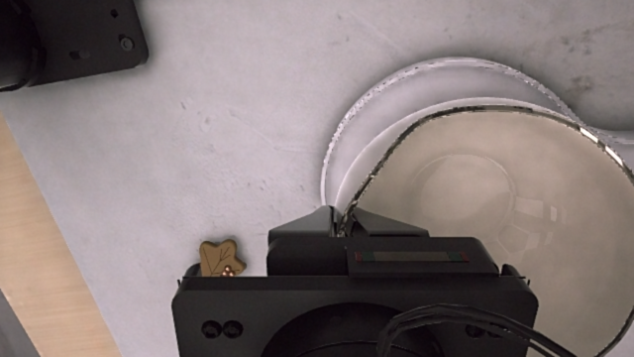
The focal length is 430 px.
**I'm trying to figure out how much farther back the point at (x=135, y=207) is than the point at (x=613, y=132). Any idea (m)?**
0.080 metres

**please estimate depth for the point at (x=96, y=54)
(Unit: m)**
0.290 metres

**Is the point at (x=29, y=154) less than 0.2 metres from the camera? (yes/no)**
No

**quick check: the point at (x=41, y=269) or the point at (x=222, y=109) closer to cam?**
The point at (x=222, y=109)

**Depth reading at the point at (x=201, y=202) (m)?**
0.336 metres

